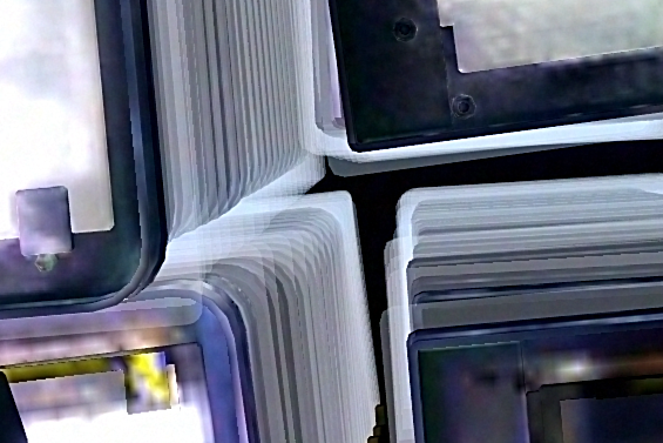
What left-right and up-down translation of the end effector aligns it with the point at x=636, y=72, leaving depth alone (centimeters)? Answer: About 4.4 centimetres right and 0.9 centimetres up.
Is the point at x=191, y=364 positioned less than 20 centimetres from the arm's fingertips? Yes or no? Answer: Yes.
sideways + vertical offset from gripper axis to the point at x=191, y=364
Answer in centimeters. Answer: It's 4.0 centimetres left and 3.3 centimetres down in the gripper's frame.
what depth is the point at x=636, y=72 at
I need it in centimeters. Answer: About 17.1 centimetres.
